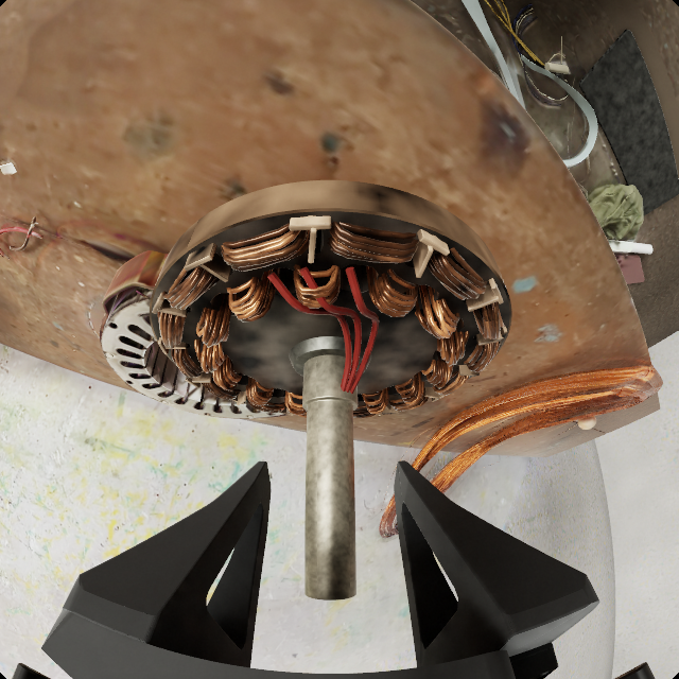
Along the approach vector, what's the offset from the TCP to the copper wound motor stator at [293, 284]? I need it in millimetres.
10 mm

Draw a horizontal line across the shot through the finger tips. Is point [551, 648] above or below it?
Below

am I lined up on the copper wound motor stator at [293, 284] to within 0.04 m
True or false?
False

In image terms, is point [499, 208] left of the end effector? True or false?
False

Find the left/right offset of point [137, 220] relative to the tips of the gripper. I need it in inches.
Left 3.4 in

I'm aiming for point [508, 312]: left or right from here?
Right

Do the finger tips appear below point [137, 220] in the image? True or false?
True

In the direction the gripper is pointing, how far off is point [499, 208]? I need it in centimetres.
4.6 cm

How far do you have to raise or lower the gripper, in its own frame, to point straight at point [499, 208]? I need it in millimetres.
Up 92 mm

